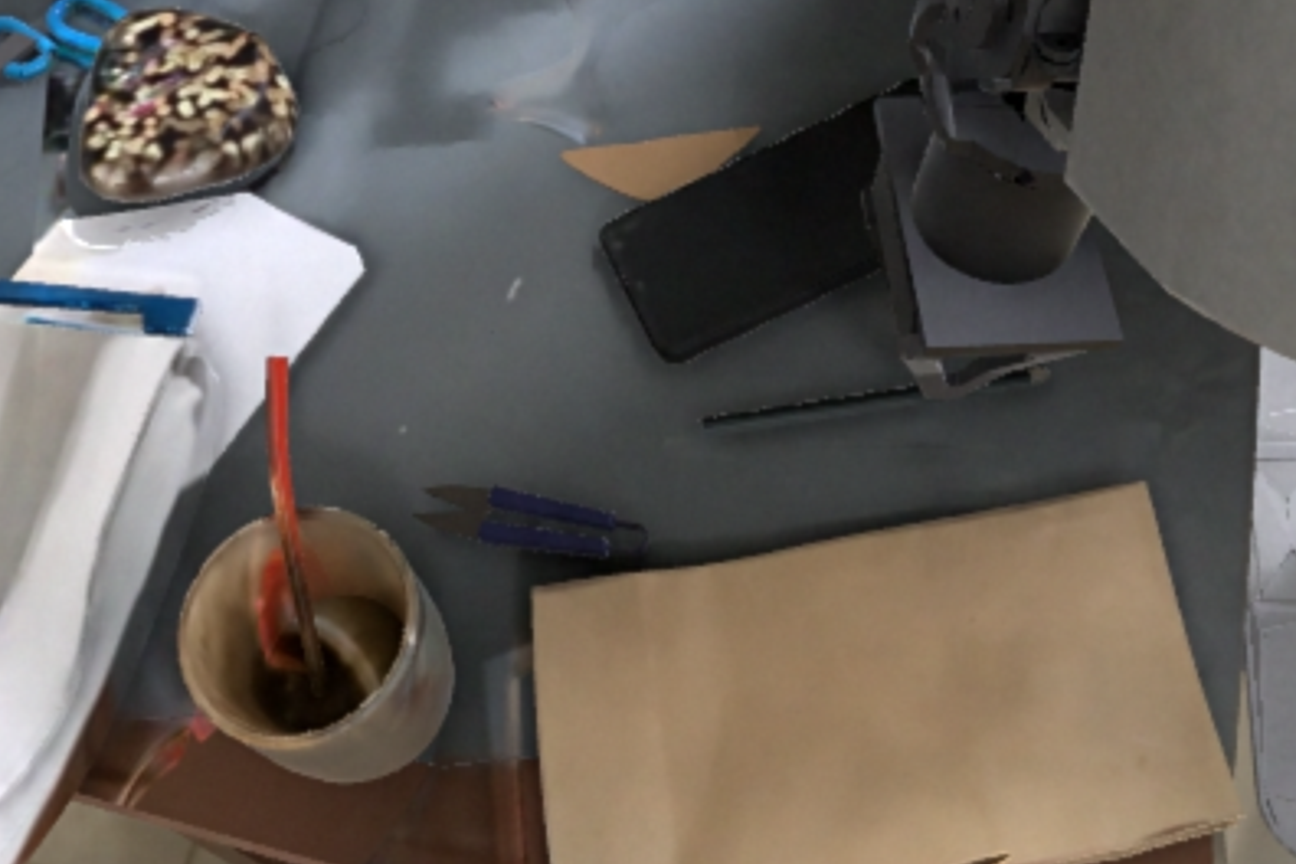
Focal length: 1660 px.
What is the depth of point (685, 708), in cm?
62.3
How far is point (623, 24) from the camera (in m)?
0.818
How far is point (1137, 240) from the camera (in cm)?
39.7
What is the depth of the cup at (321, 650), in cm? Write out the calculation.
Actual size ≈ 10.5 cm
Edges: (219, 548), (422, 750)
Apparent size = √((422 − 219)² + (750 − 548)²) = 286 px
Depth = focal length × actual size ÷ apparent size = 1660 × 10.5 ÷ 286 = 60.9 cm
